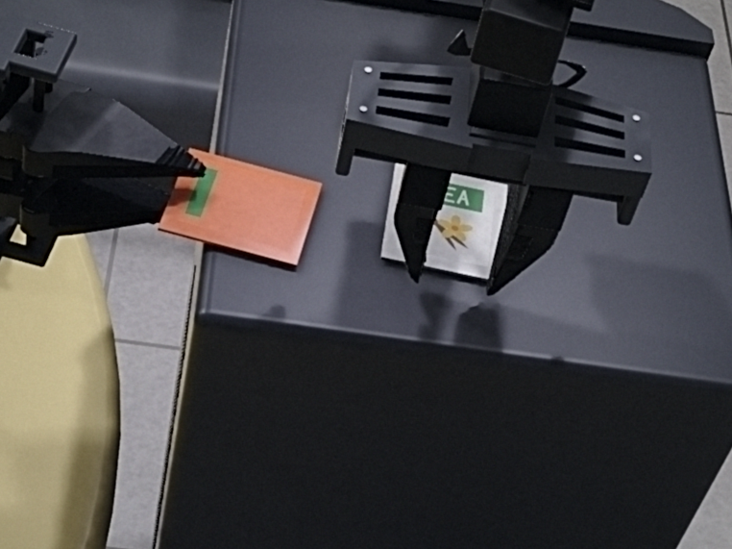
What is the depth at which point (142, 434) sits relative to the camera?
6.658 feet

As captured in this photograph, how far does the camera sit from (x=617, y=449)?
3.074ft

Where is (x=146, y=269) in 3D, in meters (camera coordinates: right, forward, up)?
(-0.280, 2.202, 0.006)

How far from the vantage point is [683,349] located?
2.988 feet

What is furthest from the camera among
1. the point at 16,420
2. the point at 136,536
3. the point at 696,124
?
the point at 136,536

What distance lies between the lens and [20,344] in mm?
1156

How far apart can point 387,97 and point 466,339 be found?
14.4 centimetres

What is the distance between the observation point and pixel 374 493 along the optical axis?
97.3cm

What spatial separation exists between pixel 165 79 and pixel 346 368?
4.231 ft

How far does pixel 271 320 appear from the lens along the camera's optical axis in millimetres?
874

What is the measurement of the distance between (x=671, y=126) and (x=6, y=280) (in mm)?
469

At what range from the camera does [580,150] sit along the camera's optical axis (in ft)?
2.689

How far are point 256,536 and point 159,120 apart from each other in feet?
3.956

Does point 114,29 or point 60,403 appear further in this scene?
point 114,29

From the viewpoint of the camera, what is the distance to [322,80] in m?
1.004

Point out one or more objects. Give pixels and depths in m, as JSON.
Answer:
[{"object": "orange sachet", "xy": [217, 215], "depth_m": 0.908}]

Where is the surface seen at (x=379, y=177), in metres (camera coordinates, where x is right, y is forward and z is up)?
(0.008, 0.958, 0.054)
